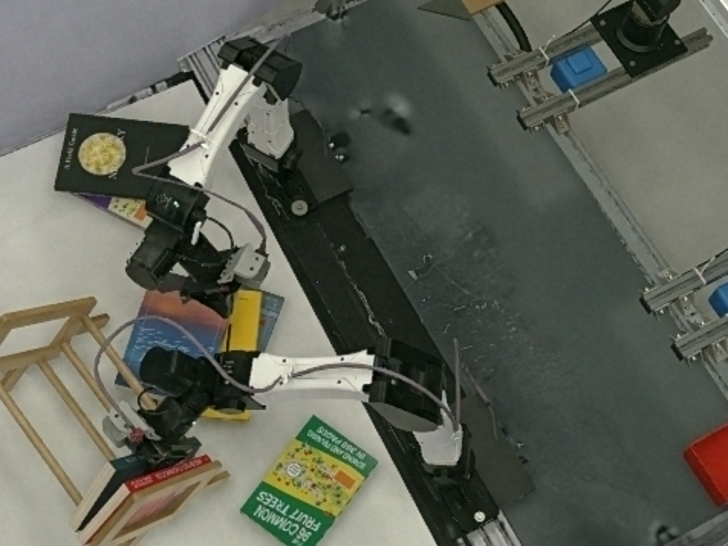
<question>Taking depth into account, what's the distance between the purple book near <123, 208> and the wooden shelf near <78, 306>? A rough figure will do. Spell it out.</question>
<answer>twenty-six centimetres</answer>
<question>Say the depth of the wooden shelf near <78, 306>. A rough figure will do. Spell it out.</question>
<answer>one hundred ninety-nine centimetres</answer>
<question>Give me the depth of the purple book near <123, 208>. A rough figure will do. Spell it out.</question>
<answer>two hundred nineteen centimetres</answer>
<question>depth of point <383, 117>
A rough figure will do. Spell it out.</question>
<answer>two hundred thirty-one centimetres</answer>
